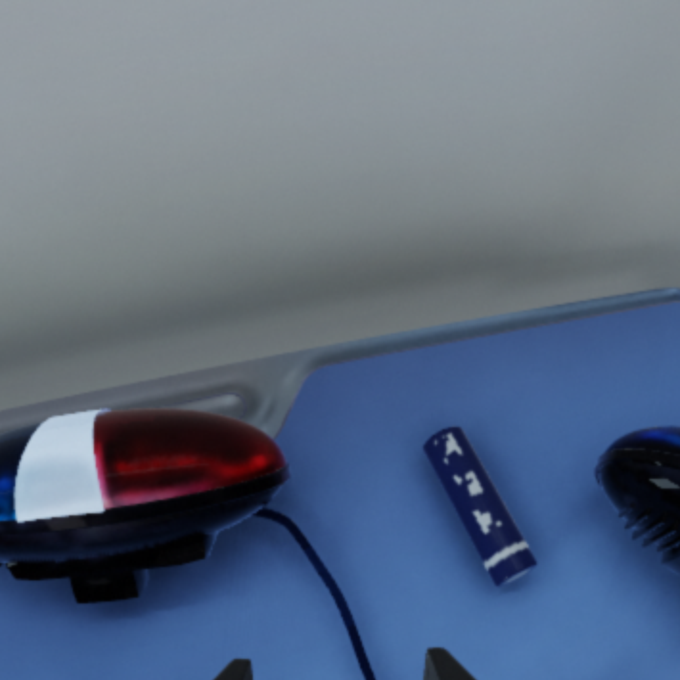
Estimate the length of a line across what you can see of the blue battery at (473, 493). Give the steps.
Real size ~ 5.0 cm
Opposite edges: (440, 430), (518, 578)
Apparent size = sqrt((518 - 440)**2 + (578 - 430)**2) = 167 px
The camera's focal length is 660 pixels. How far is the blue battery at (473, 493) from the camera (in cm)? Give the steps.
Depth = focal length * real size / apparent size = 660 * 5.0 / 167 = 19.8 cm
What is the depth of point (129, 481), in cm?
14.6
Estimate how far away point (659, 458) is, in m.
0.161
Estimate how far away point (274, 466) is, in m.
0.165
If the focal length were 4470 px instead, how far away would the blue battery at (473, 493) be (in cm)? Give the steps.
Depth = focal length * real size / apparent size = 4470 * 5.0 / 167 = 133.8 cm
